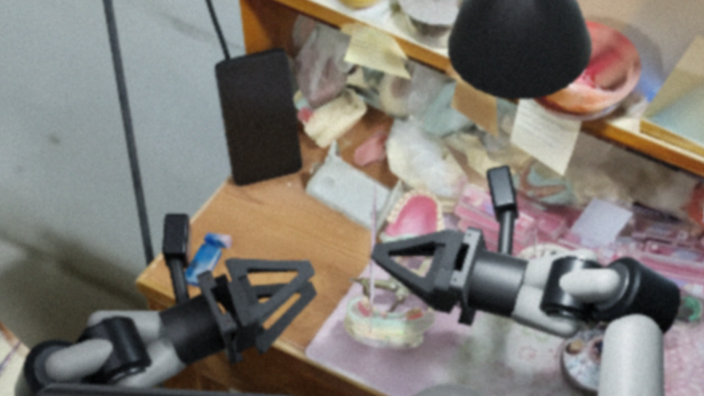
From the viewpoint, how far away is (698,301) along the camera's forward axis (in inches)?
91.71

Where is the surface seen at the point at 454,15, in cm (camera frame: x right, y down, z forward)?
(9.7, -17.3, 220.4)

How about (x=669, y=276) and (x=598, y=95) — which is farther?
(x=669, y=276)

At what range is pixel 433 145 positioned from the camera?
243.5 centimetres

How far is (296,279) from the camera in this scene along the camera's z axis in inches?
84.11

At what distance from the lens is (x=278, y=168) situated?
2471mm

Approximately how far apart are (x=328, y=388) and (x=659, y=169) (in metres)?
0.408

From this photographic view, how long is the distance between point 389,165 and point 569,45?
57.9cm

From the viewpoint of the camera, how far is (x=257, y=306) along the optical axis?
2.113 meters

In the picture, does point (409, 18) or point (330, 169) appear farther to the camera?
point (330, 169)

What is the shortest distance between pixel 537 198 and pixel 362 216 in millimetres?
186

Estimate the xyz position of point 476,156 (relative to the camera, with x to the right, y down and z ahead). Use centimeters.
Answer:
(13.1, -4.3, 244.4)

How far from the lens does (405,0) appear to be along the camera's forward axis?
7.282 ft

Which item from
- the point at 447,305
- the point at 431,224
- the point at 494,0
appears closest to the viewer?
the point at 494,0

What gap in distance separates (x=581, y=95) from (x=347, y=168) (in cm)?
39.8

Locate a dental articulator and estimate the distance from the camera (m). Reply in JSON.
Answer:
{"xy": [357, 303], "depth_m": 2.287}

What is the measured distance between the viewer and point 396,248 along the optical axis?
85.36 inches

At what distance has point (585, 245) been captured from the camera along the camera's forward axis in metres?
2.361
